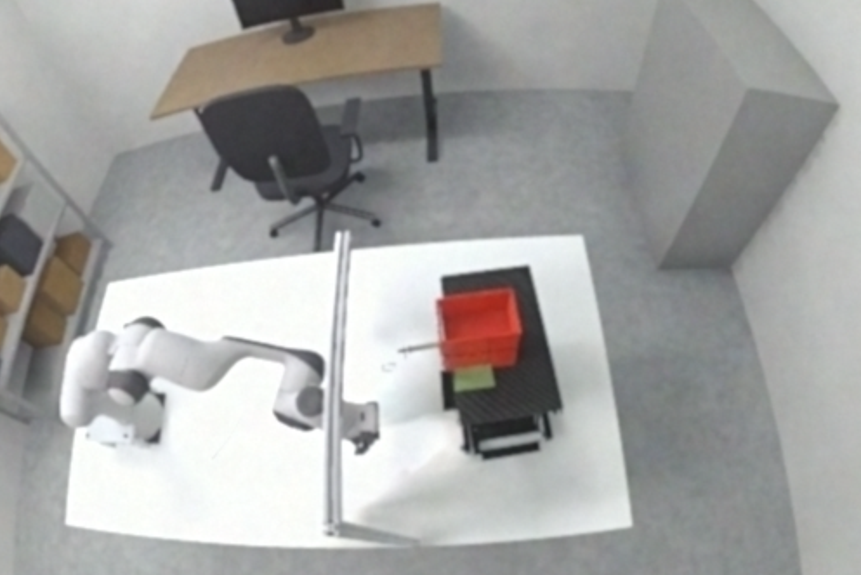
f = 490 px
For the red bin at (478, 325), the width is 16.7cm.
The camera is separated from the red bin at (478, 325) by 106.3cm.
